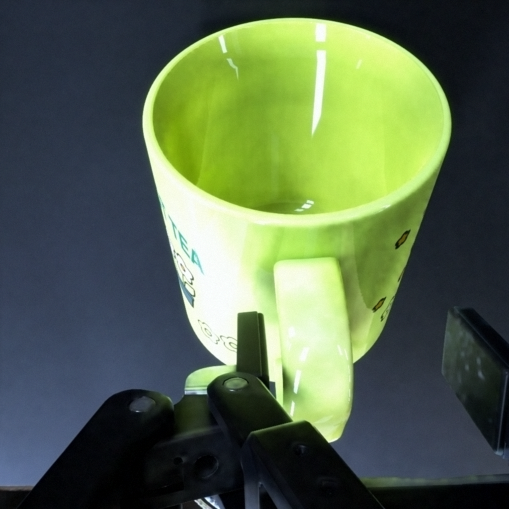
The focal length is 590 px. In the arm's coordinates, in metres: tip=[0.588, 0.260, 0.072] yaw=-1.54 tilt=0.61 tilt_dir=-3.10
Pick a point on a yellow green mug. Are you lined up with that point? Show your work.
Yellow green mug: at (262, 132)
Going straight down, the gripper lands at: (346, 304)
Error right in the picture ≈ -0.021 m
Error up in the picture ≈ 0.001 m
Picture right, in the arm's axes = (cos(yaw), sin(yaw)) = (cos(-1.54), sin(-1.54)) = (0.031, -1.000)
Picture up, in the arm's axes = (-sin(yaw), cos(yaw)) = (1.000, 0.031)
Move = error right × picture right + error up × picture up = -0.021 × (0.031, -1.000) + 0.001 × (1.000, 0.031) = (0.000, 0.021) m
Goal = tip + move = (0.588, 0.260) + (0.000, 0.021) = (0.588, 0.281) m
Length of the move = √(0.000² + 0.021²) = 0.021 m
Lined up (within 0.02 m)? 0.021 ≥ 0.02, so no
